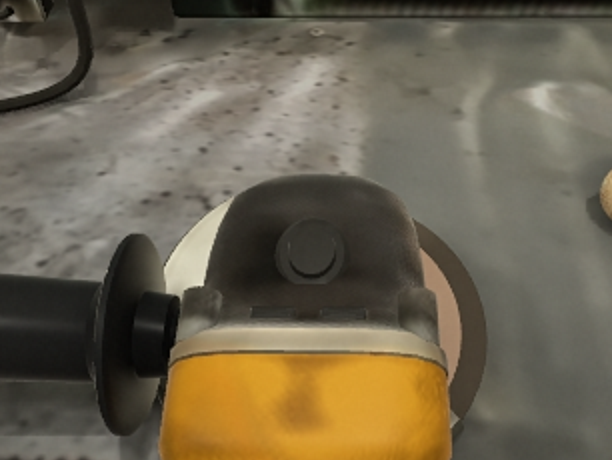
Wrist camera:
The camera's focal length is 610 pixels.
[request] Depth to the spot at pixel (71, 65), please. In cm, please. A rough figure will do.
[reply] 39 centimeters
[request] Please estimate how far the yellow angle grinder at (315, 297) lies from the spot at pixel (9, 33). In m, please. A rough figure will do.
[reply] 0.35 meters
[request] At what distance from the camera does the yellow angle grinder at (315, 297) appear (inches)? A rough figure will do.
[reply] 6 inches
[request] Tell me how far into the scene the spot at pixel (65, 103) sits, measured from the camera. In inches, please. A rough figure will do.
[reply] 14 inches
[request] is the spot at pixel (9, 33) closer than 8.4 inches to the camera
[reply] No
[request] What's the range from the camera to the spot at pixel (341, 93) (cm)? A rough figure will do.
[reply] 37 centimeters
